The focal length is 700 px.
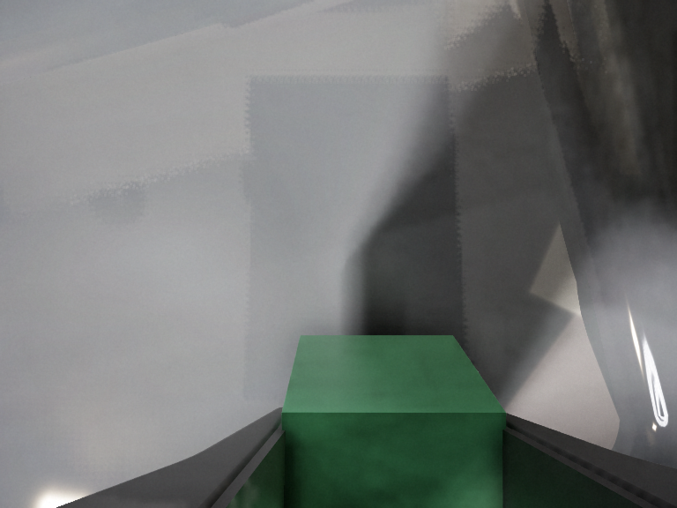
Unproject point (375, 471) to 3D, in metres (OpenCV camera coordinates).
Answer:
(0.004, 0.025, 0.082)

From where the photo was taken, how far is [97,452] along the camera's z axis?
138 mm

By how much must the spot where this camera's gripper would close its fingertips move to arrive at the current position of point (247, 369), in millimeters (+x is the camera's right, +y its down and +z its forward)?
(-23, -4, 32)

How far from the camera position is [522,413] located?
137 millimetres

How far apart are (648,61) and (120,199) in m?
0.096

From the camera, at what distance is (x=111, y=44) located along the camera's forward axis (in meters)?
0.127

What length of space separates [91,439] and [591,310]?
0.100m

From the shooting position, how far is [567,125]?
129 mm

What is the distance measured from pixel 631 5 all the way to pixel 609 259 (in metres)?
0.045

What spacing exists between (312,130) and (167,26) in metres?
0.032

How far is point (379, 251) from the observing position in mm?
133

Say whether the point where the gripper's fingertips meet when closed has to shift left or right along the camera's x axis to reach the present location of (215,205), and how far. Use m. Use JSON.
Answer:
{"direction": "left", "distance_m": 0.028}

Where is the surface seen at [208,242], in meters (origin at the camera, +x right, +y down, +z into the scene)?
(-0.024, -0.002, 0.132)

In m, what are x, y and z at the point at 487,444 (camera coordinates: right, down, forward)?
(0.017, 0.022, 0.082)

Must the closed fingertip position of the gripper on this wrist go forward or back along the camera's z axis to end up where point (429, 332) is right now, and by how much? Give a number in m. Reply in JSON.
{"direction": "forward", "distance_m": 0.031}

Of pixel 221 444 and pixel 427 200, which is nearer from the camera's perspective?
pixel 221 444

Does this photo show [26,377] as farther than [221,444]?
Yes

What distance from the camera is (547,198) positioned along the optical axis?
131 mm

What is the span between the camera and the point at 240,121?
12.9cm

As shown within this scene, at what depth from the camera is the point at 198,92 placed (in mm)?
128

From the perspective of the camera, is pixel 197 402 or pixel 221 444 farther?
pixel 197 402

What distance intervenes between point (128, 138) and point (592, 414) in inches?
4.05

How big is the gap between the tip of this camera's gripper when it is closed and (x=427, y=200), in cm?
4.7

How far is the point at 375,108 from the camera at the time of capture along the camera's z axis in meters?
0.129

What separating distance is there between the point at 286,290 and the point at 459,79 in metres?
0.050
